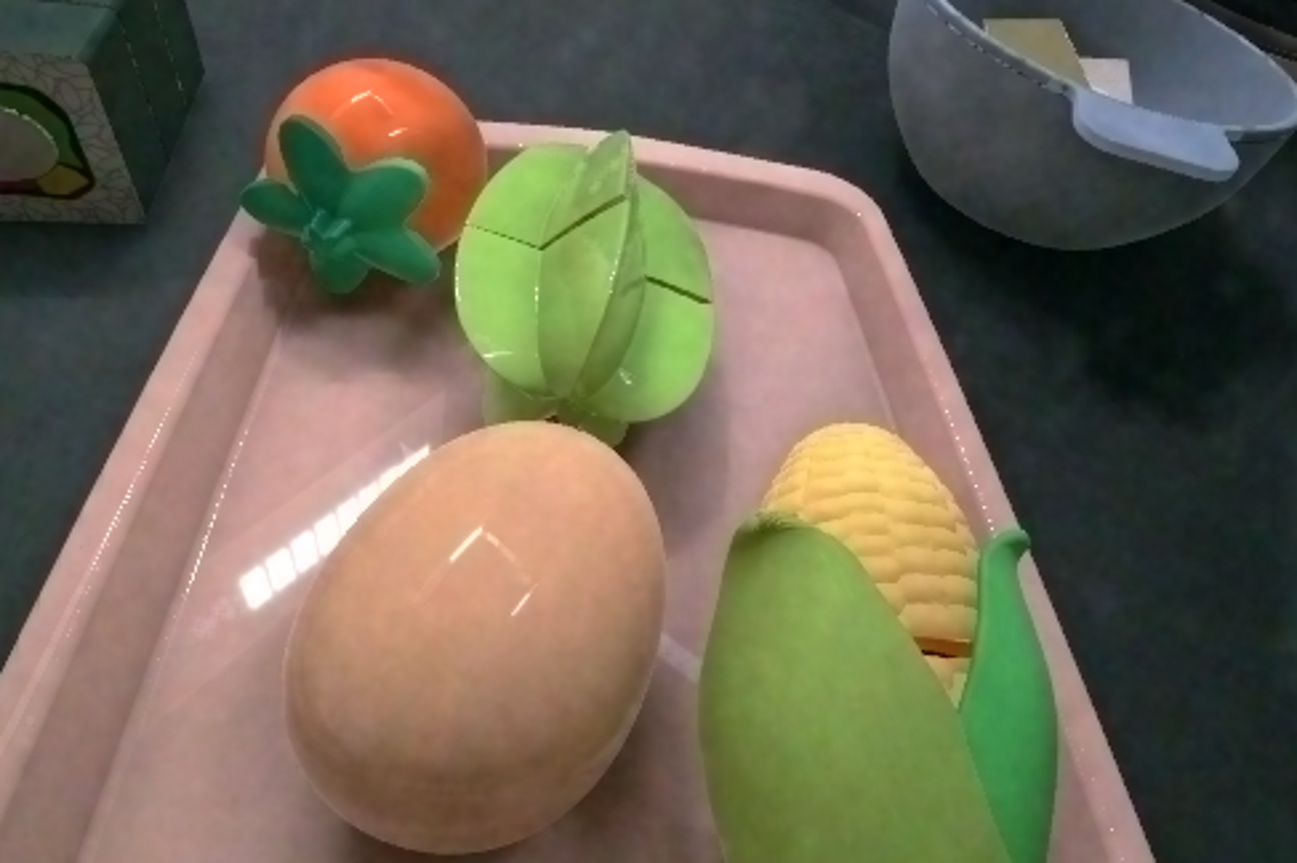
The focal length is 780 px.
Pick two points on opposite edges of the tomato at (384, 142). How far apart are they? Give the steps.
Physical size ≈ 4.7 cm
Edge pixels: (317, 277), (421, 69)
Size in pixels = √((421 − 317)² + (277 − 69)²) = 233 px
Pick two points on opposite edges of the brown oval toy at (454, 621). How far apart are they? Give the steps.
Physical size ≈ 3.9 cm
Edge pixels: (328, 558), (637, 713)
Size in pixels = √((637 − 328)² + (713 − 558)²) = 346 px
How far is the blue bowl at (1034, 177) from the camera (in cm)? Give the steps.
Physical size ≈ 10.4 cm
Edge pixels: (897, 4), (1227, 197)
Size in pixels = √((1227 − 897)² + (197 − 4)²) = 382 px
Distance = focal length × physical size ÷ size in pixels = 780 × 10.4 ÷ 382 = 21.2 cm
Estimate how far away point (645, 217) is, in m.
0.16
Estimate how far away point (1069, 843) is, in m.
0.11
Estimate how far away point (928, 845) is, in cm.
7.8
